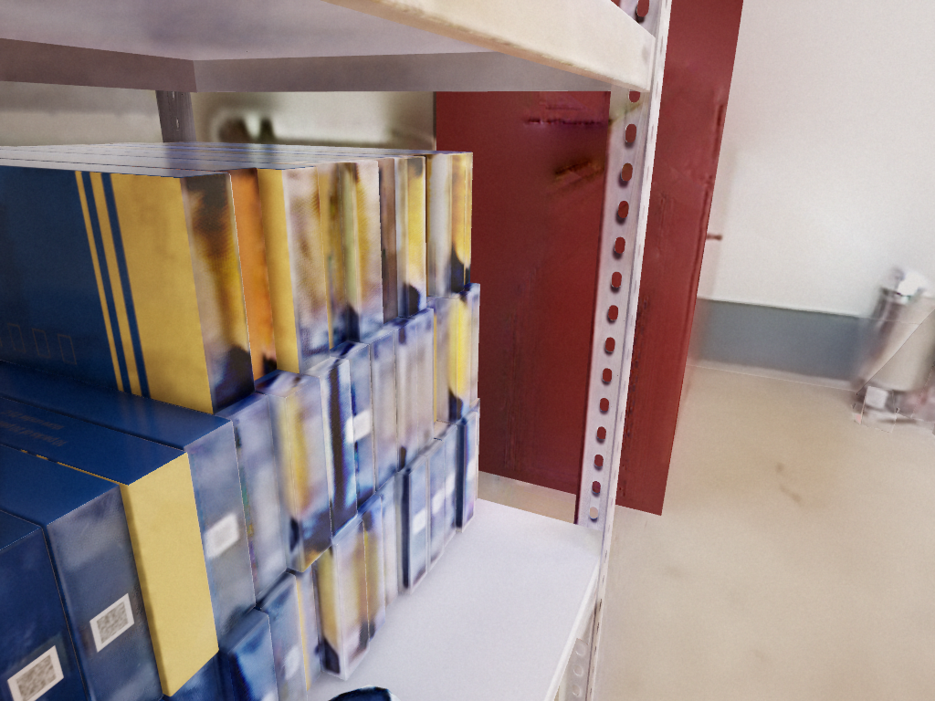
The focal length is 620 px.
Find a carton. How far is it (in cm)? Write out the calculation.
Pixel: (309, 507)
Edges: (286, 371), (304, 571)
Span in the image = sqrt((304 - 286)**2 + (571 - 371)**2) = 201 px
Actual span ~ 10.5 cm
Distance from the camera = focal length * actual span / span in the image = 620 * 10.5 / 201 = 32.4 cm
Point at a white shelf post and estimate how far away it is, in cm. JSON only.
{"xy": [617, 144], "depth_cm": 42.1}
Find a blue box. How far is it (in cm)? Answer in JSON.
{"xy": [119, 624], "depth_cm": 22.7}
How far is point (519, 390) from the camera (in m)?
1.129
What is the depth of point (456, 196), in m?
0.438
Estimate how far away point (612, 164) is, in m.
0.427
